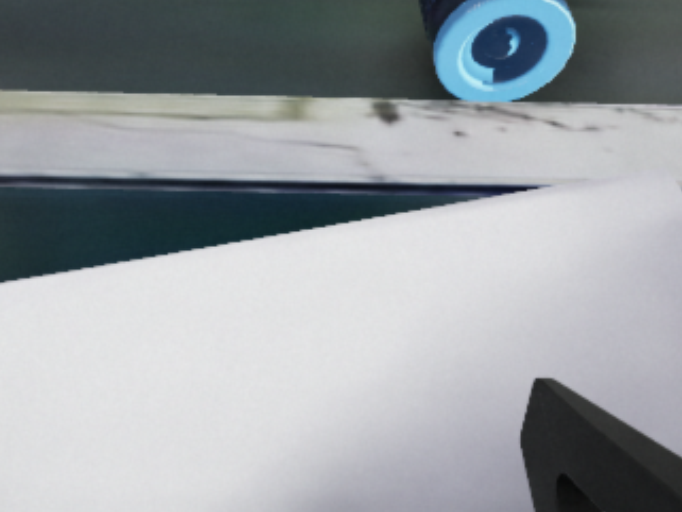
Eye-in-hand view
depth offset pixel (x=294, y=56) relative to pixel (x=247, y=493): 15.8 cm
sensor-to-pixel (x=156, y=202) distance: 25.6 cm
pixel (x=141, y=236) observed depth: 24.7 cm
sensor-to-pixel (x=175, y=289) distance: 18.7 cm
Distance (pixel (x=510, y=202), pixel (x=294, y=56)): 14.9 cm
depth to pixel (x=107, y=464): 15.8 cm
